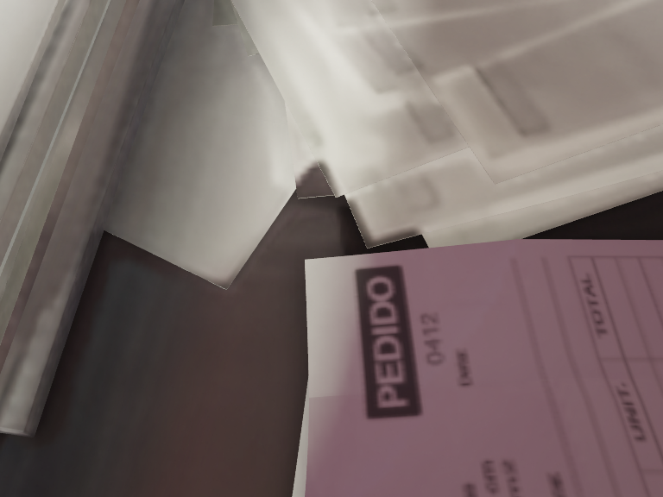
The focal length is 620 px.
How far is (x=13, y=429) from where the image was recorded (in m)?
0.135

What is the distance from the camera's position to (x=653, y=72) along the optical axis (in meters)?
0.181

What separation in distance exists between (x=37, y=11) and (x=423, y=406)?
5.23 inches

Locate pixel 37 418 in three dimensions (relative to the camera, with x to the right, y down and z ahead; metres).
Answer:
(-0.068, 0.039, 0.140)

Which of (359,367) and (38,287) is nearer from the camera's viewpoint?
(359,367)

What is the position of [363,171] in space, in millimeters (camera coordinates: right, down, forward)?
(8, -20, 163)

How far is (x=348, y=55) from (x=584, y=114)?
0.224 feet

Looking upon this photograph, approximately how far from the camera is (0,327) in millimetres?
136

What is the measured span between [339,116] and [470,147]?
3.7 centimetres

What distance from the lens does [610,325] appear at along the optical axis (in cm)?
13.5

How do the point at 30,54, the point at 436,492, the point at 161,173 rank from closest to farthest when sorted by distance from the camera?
1. the point at 436,492
2. the point at 30,54
3. the point at 161,173

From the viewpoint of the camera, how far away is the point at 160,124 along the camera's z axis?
0.183 meters

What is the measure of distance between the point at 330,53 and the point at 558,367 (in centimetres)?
10.8

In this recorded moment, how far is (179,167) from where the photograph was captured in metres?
0.175

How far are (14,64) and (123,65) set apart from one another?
46mm

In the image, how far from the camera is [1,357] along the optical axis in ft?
0.459

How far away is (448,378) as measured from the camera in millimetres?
129

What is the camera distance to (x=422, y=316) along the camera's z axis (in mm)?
137

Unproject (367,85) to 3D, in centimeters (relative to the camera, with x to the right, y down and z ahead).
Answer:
(1.0, -4.6, 17.7)

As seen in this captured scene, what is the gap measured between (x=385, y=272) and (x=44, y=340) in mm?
82

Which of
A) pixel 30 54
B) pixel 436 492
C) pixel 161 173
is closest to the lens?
pixel 436 492

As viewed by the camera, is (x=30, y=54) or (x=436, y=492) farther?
(x=30, y=54)

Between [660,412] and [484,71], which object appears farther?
[484,71]
